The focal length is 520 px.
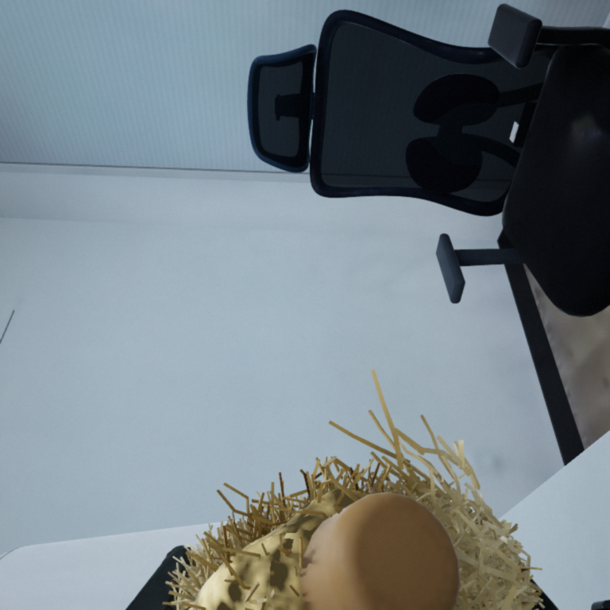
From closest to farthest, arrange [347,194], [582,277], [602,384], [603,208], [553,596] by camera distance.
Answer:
[553,596] < [603,208] < [582,277] < [347,194] < [602,384]

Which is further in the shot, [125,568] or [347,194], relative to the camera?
[347,194]

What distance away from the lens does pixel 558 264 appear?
1.227 metres

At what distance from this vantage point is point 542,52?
1314 mm

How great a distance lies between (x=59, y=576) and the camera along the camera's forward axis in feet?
0.556

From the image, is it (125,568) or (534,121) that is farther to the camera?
(534,121)

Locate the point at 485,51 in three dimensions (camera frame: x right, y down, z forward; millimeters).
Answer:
(448, -629, 1293)

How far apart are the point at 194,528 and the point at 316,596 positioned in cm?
16.5

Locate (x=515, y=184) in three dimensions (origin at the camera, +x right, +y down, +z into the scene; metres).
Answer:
(0.595, -0.341, 1.477)

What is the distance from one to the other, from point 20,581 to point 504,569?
16.9 centimetres

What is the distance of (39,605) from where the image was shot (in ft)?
0.521

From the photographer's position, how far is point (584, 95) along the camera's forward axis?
44.73 inches

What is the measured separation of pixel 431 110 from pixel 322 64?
328 mm

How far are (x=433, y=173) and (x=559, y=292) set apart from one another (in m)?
0.501

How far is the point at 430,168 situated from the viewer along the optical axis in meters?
1.498

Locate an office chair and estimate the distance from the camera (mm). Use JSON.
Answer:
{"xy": [531, 153], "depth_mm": 1385}

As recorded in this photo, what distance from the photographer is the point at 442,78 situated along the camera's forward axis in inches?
52.71

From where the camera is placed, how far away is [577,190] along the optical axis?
1.162 metres
